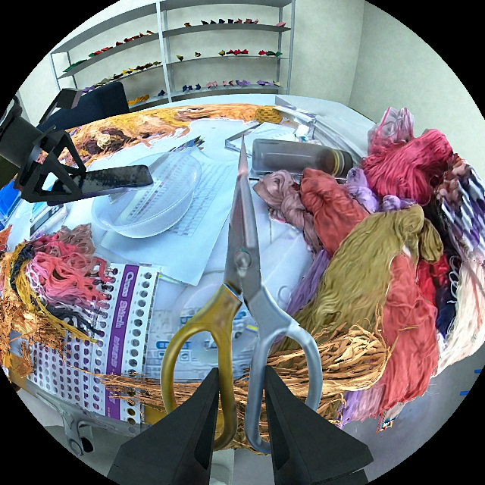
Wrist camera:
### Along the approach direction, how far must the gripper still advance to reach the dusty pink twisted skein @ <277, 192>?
The dusty pink twisted skein @ <277, 192> is 21.5 cm ahead.

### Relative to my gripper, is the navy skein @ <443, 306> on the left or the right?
Right, as far as I can tell.

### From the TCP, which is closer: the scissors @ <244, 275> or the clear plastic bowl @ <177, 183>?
The scissors — that one's closer.

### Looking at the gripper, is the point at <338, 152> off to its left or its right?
right

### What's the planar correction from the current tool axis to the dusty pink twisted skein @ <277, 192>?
To line the gripper up with the dusty pink twisted skein @ <277, 192> in its own frame, it should move 5.5 cm to the right and 11.7 cm up.

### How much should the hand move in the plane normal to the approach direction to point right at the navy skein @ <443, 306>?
The sideways and vertical offset from the gripper's axis to the navy skein @ <443, 306> is 26.9 cm to the right and 1.5 cm down.

